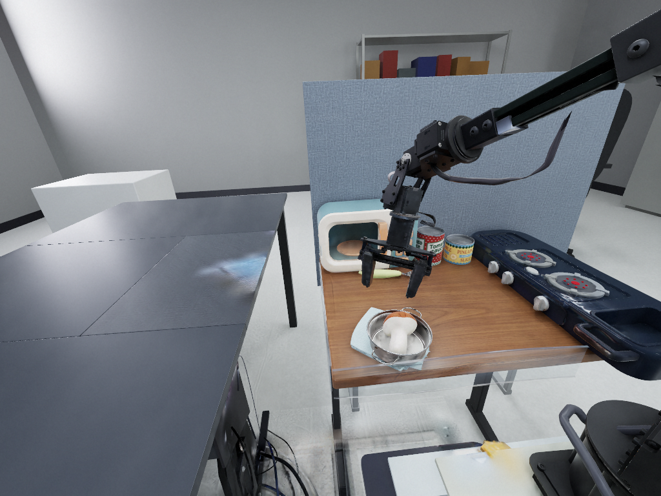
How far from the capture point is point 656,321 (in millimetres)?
449

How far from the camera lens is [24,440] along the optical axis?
0.974 ft

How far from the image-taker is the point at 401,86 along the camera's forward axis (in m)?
0.623

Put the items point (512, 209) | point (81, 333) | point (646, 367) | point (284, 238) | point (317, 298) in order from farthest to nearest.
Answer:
point (317, 298) → point (284, 238) → point (512, 209) → point (81, 333) → point (646, 367)

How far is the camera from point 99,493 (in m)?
0.251

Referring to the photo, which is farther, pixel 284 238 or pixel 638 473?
pixel 284 238

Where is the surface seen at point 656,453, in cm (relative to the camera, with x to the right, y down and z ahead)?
(19.9, 12.5, 17.0)

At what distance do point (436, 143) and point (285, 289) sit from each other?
4.031ft

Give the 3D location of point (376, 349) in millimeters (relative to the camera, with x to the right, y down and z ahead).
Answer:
(69, 155, 425)

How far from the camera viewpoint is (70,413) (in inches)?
12.69

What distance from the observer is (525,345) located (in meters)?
0.452

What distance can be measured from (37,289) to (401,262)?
738 mm

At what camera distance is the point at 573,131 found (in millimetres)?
698

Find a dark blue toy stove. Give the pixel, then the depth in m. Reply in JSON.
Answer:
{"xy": [543, 276], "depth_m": 0.560}

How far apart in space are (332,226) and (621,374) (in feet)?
4.749

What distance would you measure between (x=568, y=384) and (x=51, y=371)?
1598 millimetres

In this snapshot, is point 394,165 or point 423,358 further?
point 394,165

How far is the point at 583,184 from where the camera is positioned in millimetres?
760
